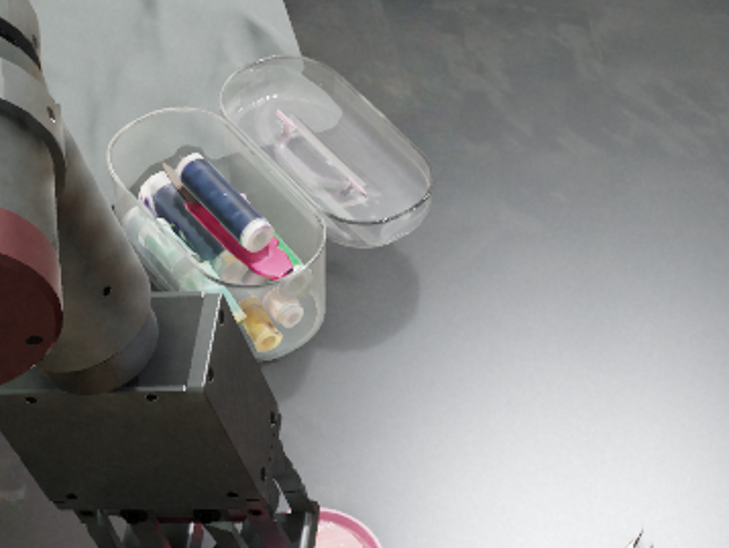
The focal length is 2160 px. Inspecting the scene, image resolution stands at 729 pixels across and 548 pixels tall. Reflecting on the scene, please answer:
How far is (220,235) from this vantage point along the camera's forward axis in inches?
40.70

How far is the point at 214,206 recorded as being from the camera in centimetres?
103.0

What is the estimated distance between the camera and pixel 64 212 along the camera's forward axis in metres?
0.654

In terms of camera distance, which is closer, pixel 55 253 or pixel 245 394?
pixel 55 253

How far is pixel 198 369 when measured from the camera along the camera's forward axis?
720 mm

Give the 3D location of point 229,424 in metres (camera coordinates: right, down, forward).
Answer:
(-0.046, 0.051, 0.740)

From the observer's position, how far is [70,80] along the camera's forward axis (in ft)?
3.743

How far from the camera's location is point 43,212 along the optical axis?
1.866ft

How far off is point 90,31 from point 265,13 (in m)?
0.095

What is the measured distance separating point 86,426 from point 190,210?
312mm

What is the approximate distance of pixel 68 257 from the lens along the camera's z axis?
2.182 feet

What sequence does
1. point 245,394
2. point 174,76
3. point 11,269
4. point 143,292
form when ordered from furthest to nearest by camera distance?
point 174,76 > point 245,394 > point 143,292 > point 11,269

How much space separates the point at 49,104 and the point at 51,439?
7.65 inches

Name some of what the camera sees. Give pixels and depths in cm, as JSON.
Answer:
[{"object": "navy thread spool", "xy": [222, 202], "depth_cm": 102.7}]

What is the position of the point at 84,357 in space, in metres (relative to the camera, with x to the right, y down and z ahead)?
(-0.090, 0.027, 0.700)

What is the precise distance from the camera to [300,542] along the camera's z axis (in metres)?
0.836

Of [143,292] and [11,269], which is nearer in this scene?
[11,269]

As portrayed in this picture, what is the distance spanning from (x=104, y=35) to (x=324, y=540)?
347 millimetres
